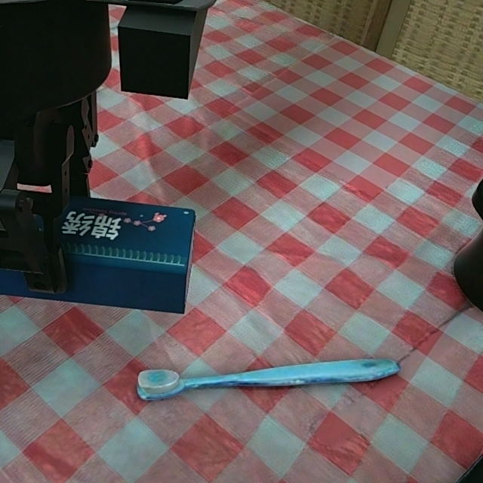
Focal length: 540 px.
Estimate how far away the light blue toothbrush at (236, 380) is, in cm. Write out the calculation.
Actual span ≈ 18.0 cm
Opposite edges: (137, 385), (396, 372)
Span in pixels = √((396 − 137)² + (385 − 372)²) = 259 px
Depth = focal length × actual span ÷ span in pixels = 540 × 18.0 ÷ 259 = 37.5 cm
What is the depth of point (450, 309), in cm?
44.0
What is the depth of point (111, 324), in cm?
38.7
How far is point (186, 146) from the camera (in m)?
0.55
